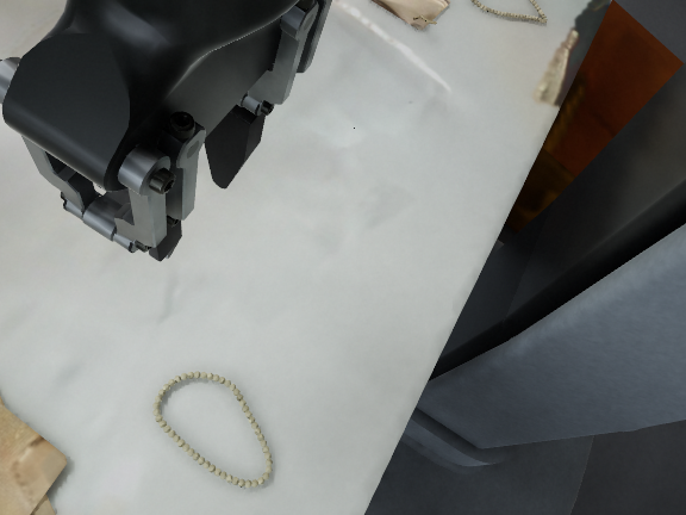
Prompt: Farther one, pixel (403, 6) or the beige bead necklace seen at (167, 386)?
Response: pixel (403, 6)

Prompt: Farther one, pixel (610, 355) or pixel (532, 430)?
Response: pixel (532, 430)

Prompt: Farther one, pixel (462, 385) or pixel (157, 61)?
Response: pixel (462, 385)

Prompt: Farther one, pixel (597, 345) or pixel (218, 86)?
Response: pixel (597, 345)

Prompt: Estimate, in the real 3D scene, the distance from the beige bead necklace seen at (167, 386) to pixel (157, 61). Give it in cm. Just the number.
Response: 20.9

